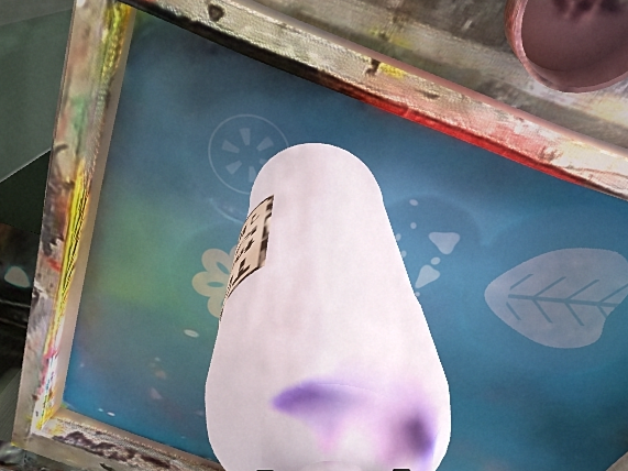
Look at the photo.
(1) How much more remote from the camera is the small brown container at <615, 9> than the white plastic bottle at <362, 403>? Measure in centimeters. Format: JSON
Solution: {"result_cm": 17.8}
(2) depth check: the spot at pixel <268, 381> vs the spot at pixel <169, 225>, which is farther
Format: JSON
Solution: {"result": "spot at pixel <169, 225>"}
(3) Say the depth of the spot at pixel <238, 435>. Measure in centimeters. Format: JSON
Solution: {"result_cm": 16.4}
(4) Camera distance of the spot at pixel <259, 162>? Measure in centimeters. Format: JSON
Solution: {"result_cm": 40.9}
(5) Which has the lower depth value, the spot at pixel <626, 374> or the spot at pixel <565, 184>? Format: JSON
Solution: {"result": "spot at pixel <565, 184>"}
